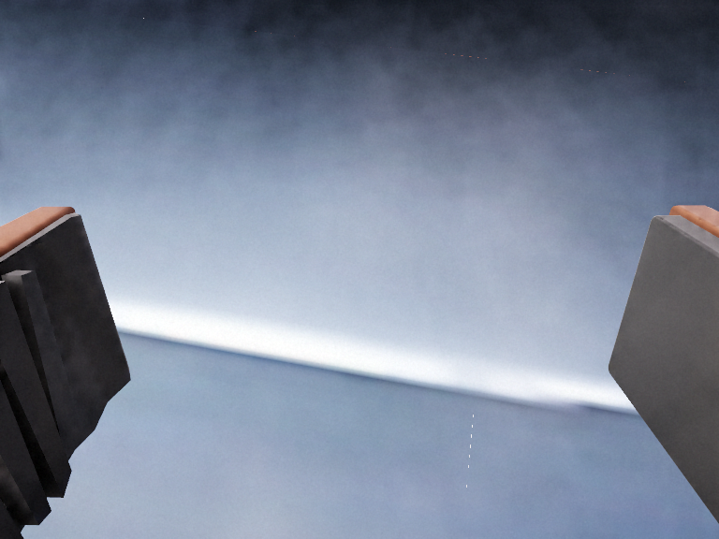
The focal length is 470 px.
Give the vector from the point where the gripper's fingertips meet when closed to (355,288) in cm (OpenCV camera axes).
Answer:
(-0.6, 1.7, 46.2)

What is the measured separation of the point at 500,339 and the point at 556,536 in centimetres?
18.8

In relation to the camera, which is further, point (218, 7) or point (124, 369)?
point (218, 7)

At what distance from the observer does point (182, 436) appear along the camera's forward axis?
0.476 metres

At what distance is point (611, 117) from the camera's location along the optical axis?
604 mm

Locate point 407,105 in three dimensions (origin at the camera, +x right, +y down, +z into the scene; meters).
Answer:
(0.063, -0.216, 0.619)

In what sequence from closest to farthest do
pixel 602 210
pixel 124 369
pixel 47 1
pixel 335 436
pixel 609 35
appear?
pixel 124 369
pixel 335 436
pixel 602 210
pixel 609 35
pixel 47 1

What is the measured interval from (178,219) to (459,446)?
406 millimetres

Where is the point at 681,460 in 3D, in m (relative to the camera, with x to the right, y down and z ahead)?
(0.038, 0.022, 0.055)

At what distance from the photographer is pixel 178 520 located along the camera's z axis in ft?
1.470

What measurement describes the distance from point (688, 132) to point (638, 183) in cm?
10.7

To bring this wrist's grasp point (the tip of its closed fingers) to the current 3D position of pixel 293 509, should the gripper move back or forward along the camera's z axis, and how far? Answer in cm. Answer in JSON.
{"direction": "forward", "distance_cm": 38.3}

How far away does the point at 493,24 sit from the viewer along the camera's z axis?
2.185ft

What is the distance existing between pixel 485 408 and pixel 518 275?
15.2cm

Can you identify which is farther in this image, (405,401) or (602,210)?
(602,210)

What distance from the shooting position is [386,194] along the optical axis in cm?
57.1

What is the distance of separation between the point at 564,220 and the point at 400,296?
215mm

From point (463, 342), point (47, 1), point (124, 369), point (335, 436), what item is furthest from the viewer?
point (47, 1)

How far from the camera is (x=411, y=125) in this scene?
60.7cm

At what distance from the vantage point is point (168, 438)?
18.71 inches

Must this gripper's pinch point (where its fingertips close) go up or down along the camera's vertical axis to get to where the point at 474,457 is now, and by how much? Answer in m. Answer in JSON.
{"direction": "down", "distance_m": 0.180}

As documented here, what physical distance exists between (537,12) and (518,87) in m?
0.141

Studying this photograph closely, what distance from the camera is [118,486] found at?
46.0 centimetres

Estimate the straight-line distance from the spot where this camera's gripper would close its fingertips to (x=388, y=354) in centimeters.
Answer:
44.3

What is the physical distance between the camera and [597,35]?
0.654 meters

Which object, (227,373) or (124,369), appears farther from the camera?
(227,373)

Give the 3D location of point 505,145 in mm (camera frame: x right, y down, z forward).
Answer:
(183, -156, 592)
